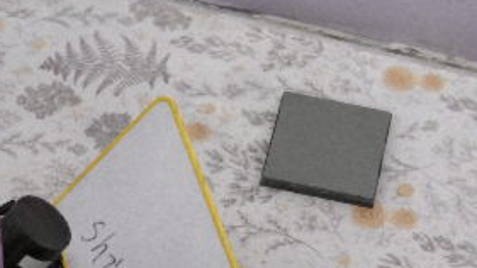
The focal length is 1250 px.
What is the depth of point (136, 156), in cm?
127.8
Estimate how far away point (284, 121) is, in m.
1.449
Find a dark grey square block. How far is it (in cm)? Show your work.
Pixel: (296, 160)
Edge pixels: (271, 137), (383, 160)
Apparent span = √((383 − 271)² + (160 − 137)²) = 114 px
Real span ≈ 13.0 cm
Depth = focal length × real span ÷ apparent span = 1250 × 13.0 ÷ 114 = 142.5 cm
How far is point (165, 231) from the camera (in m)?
1.232
